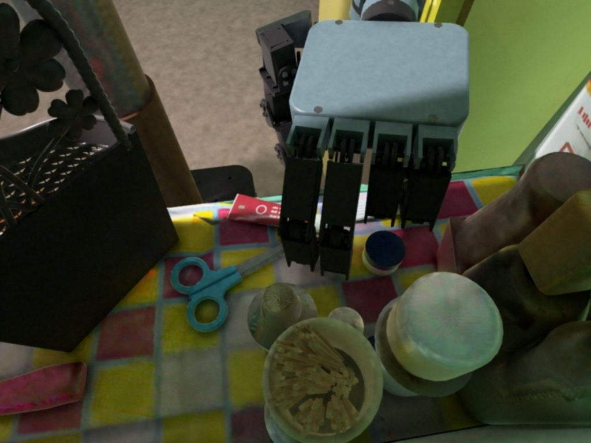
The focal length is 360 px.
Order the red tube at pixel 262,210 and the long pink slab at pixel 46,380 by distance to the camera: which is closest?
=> The long pink slab.
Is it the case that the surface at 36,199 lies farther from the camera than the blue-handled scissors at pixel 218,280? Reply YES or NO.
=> NO.
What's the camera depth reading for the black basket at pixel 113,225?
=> 245 mm.
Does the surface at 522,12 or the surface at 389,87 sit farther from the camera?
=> The surface at 522,12.
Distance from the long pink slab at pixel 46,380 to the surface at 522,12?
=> 628 mm.
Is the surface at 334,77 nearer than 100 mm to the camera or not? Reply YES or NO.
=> NO.
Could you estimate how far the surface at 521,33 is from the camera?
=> 486 mm.
